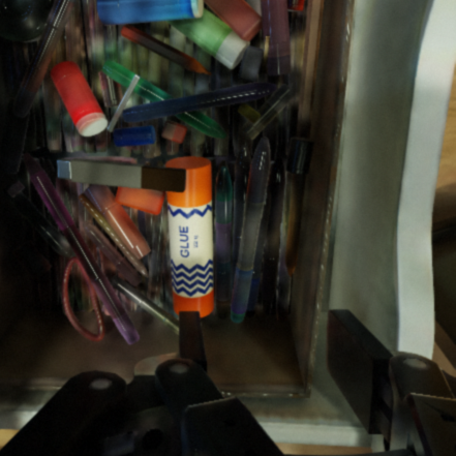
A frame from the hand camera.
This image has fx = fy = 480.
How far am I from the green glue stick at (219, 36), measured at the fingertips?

14.9 centimeters

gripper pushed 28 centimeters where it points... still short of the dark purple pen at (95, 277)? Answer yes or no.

no

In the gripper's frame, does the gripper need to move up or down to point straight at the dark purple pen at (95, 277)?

down

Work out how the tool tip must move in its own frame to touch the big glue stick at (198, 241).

1.6 centimeters to the left, then 0.8 centimeters up, then 11.2 centimeters forward

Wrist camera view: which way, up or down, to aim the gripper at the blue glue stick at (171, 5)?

up

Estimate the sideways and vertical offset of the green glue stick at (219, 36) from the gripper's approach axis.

0.6 centimeters to the left, then 11.6 centimeters up

